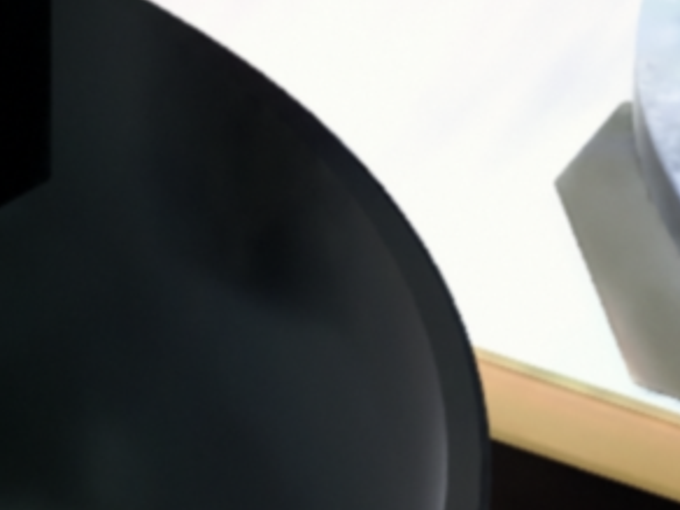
So how far away from us is pixel (59,173) in this picture? 501mm
So how far away from us is pixel (327,133) in this picture? 469mm
So how far away from us is pixel (82,131) in this picture? 496mm
So how far away from us is pixel (664,208) in this picture? 788mm
So how far away from us is pixel (1,29) in this picture? 445mm
